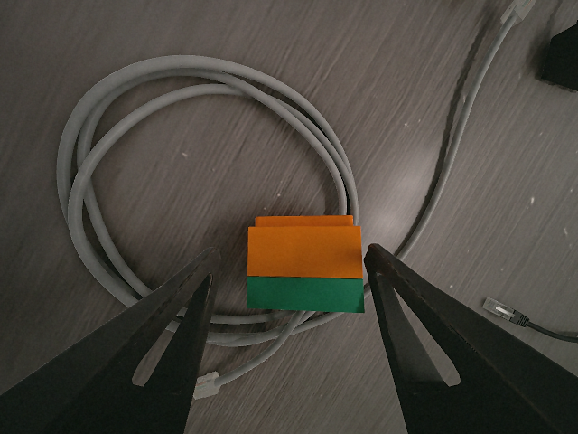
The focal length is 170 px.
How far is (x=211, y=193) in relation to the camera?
0.423 ft

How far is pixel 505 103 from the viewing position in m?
0.155

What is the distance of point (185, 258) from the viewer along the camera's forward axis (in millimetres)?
131

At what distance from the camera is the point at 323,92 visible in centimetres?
13.3

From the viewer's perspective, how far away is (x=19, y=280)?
0.118 metres

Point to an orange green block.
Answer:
(348, 295)

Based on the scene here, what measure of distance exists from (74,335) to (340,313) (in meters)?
0.199

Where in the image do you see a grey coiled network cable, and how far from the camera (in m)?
(99, 98), 0.104 m

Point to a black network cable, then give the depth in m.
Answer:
(516,319), 0.168 m

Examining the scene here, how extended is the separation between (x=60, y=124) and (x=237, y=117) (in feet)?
0.365

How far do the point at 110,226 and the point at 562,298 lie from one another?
0.433 metres

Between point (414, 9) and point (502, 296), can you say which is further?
point (502, 296)

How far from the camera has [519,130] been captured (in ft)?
0.525

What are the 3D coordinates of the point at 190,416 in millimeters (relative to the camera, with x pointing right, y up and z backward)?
(-82, -166, -145)

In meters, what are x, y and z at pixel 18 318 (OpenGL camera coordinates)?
(-0.186, -0.070, -0.120)

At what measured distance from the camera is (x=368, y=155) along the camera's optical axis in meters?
0.143

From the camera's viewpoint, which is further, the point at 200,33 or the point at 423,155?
the point at 423,155

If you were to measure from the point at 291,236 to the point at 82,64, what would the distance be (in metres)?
0.171

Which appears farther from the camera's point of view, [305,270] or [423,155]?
[423,155]

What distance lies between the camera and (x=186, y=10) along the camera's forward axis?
115mm
